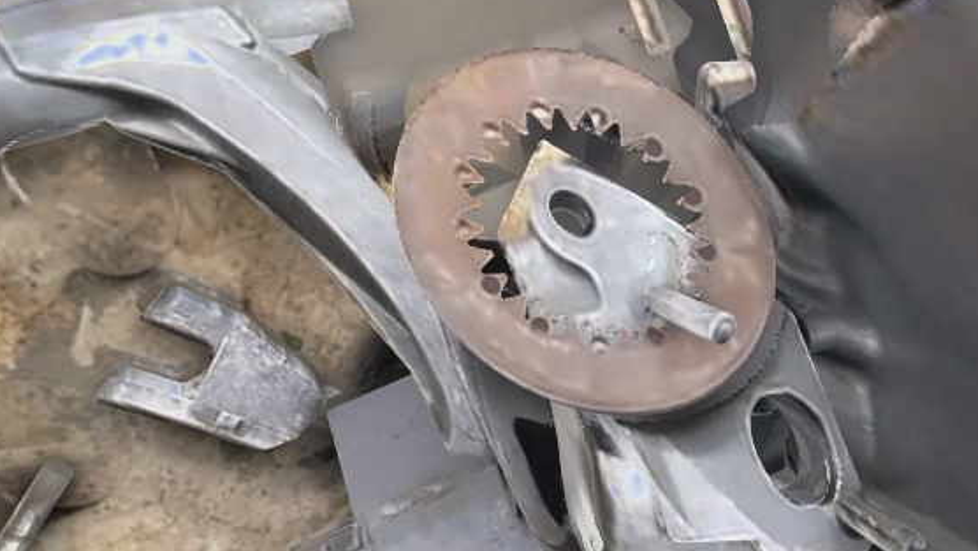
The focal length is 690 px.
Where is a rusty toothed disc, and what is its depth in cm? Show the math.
Pixel: (440, 203)
Opposite edges: (437, 84), (731, 379)
Span in the image = sqrt((731 - 437)**2 + (379 - 84)**2) = 416 px
True span ~ 11.5 cm
Depth = focal length * true span / span in the image = 690 * 11.5 / 416 = 19.1 cm
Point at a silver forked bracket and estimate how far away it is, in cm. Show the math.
Pixel: (275, 402)
Opposite edges: (196, 431), (247, 317)
Span in the image = sqrt((247 - 196)**2 + (431 - 317)**2) = 125 px
True span ~ 6.4 cm
Depth = focal length * true span / span in the image = 690 * 6.4 / 125 = 35.3 cm
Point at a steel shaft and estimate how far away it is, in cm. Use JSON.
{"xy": [30, 504], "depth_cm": 33.7}
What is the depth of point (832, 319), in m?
0.19
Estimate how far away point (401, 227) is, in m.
0.19
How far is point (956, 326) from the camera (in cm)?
16.7
